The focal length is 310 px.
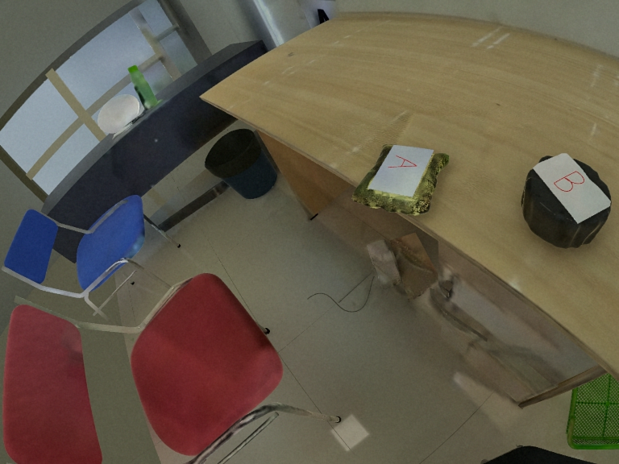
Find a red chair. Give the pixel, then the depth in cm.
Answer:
[205, 340], 64.0 cm

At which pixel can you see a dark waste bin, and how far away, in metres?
[251, 163], 1.482 metres

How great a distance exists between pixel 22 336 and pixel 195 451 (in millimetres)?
452

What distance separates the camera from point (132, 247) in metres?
1.05

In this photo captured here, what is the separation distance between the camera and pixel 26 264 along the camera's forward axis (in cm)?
84.1

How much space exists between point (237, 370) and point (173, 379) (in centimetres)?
18.4

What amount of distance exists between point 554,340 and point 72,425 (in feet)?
2.73

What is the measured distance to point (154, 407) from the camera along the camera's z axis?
583mm

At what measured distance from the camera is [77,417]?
1.294 feet

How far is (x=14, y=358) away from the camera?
0.36 metres

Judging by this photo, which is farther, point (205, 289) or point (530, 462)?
point (205, 289)

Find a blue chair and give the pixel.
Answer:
[129,217]

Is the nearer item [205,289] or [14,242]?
[205,289]

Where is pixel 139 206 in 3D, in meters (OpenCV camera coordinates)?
(-0.783, -0.117, 1.252)

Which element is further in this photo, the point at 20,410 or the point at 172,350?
the point at 172,350

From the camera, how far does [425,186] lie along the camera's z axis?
29.0 cm

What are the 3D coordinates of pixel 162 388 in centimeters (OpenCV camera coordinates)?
(-35.0, 37.3, 60.3)

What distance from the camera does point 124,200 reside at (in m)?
1.32

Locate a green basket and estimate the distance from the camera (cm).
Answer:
[578, 437], 47.2 cm

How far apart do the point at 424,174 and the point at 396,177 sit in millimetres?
30

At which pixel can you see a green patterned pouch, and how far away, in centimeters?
(406, 190), 29.2 centimeters

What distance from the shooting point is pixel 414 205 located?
0.931ft
